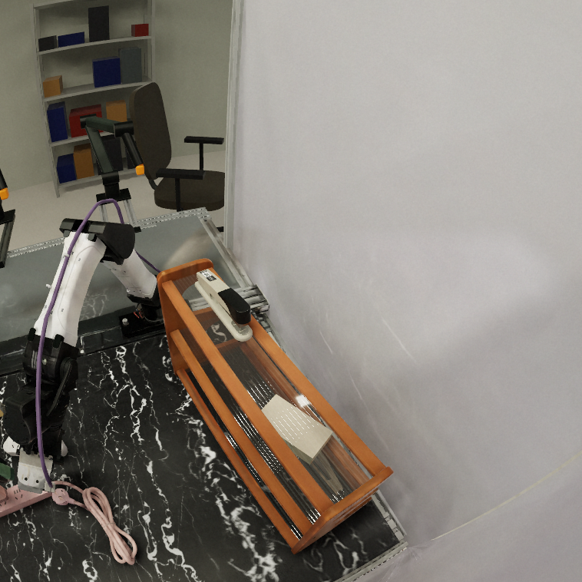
The pink power strip seen at (11, 505) is how far from the camera?
=> 48.7 centimeters
Estimate the camera's range to the coiled pink cable seen at (57, 497).
=> 53.6 centimeters
Kindly provide the distance between the orange wooden rack seen at (302, 475) and the pink power strip seen at (11, 505).
=> 59.5 centimeters
Could you figure out which of the surface at (9, 279) and the orange wooden rack seen at (302, 475) is farther away?
=> the surface at (9, 279)
